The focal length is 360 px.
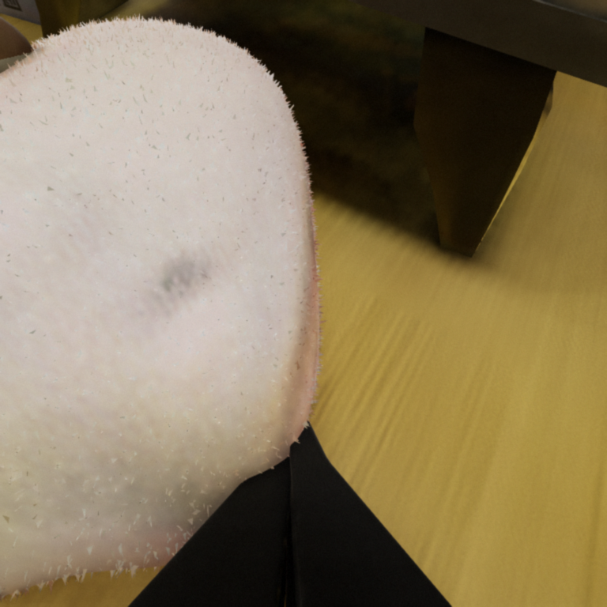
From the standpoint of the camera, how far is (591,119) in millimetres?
327

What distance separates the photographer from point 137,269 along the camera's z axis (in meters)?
0.066

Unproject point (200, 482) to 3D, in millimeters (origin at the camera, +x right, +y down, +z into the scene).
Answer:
(-19, 32, 65)

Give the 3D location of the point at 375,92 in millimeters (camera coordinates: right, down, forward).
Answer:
(63, -185, 320)

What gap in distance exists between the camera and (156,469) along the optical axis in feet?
0.203

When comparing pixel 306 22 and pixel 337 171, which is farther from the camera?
pixel 306 22

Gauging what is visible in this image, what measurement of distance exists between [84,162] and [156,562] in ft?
0.242

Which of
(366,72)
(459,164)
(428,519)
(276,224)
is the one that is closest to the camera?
(276,224)

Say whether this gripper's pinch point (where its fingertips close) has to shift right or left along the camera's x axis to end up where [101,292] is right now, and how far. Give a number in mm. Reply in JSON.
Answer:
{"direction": "left", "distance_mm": 31}

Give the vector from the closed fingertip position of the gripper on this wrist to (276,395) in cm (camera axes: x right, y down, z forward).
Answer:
(-0.2, -1.7, -3.6)

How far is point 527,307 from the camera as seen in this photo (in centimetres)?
21.6

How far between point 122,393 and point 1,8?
0.460 meters

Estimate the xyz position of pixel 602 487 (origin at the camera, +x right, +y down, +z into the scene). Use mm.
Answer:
(138, 85, 168)

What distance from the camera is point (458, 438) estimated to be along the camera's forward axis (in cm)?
17.4

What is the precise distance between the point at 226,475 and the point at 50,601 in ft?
0.416

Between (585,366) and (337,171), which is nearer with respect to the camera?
(585,366)

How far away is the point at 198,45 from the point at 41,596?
0.192 meters

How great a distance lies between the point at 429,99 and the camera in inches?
6.39

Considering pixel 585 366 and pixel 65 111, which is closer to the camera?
pixel 65 111

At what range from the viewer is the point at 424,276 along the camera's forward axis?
221 mm

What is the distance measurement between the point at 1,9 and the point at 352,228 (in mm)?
389

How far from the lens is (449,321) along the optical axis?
0.207 metres

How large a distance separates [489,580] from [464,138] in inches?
7.58

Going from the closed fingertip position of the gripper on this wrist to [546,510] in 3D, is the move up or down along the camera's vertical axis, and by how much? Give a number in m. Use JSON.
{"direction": "down", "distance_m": 0.055}

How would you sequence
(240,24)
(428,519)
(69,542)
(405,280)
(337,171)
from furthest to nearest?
(240,24) → (337,171) → (405,280) → (428,519) → (69,542)

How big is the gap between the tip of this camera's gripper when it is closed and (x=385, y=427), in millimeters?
78

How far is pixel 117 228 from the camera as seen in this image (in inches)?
2.56
